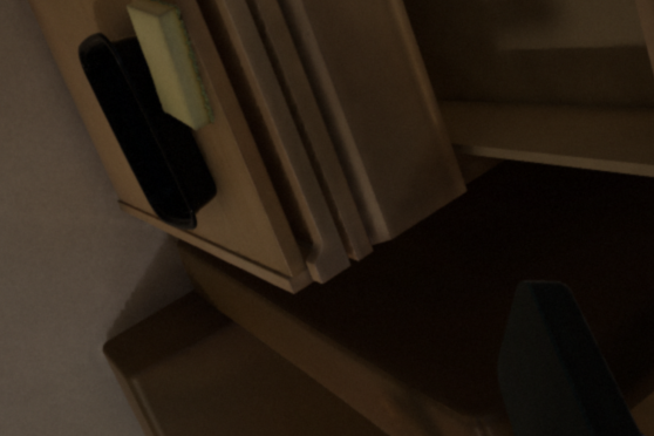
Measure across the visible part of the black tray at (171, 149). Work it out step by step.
Actual size ≈ 20.3 cm
Edge pixels: (104, 35), (196, 220)
Apparent size = √((196 - 104)² + (220 - 35)²) = 207 px
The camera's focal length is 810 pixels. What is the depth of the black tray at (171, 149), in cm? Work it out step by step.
Depth = focal length · actual size / apparent size = 810 · 20.3 / 207 = 79.4 cm
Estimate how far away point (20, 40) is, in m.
1.174
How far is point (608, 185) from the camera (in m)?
0.945
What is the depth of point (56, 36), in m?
1.123
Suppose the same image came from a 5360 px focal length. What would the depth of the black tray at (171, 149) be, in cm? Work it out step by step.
Depth = focal length · actual size / apparent size = 5360 · 20.3 / 207 = 525.6 cm
